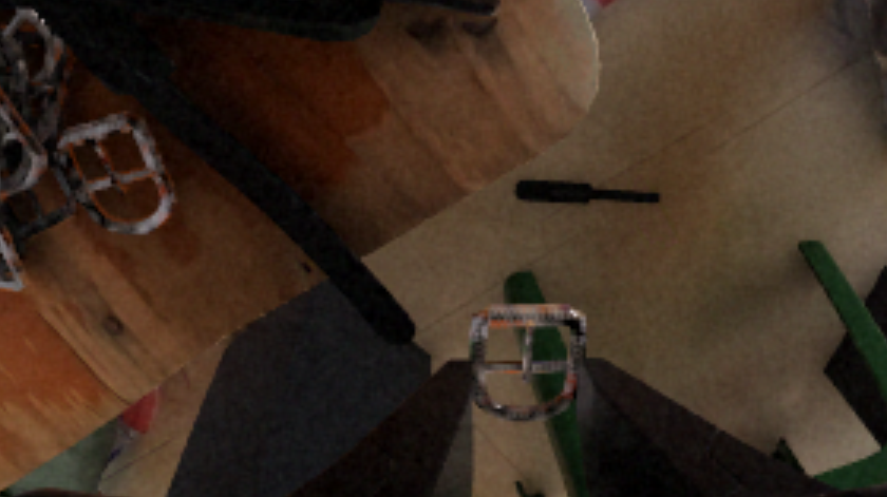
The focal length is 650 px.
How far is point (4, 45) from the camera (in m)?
0.084
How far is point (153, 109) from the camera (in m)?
0.091
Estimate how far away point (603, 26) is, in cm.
47.1
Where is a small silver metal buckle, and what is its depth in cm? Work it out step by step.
Position in the image: (578, 318)
Opposite edges: (472, 362), (582, 362)
Size in the image = 582 − 472 = 110 px
Actual size ≈ 1.8 cm
Distance from the camera = focal length × actual size / size in the image = 650 × 1.8 / 110 = 10.6 cm
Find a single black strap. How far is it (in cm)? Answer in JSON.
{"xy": [536, 188], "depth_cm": 52.8}
